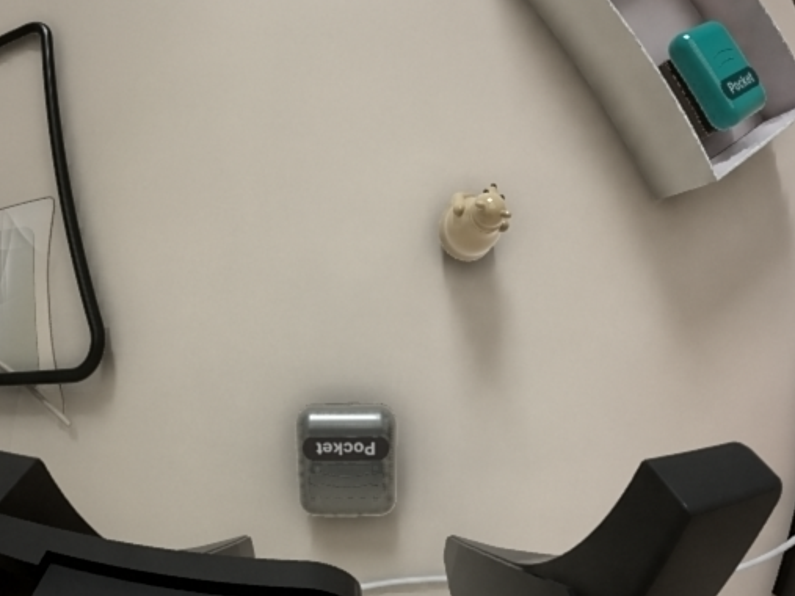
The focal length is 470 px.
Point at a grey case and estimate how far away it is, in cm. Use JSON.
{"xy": [347, 435], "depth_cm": 17.3}
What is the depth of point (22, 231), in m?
0.20
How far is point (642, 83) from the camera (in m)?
0.16
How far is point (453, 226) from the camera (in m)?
0.17
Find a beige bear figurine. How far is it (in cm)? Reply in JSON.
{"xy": [483, 226], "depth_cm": 15.6}
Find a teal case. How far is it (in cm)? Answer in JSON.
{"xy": [731, 93], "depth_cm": 14.7}
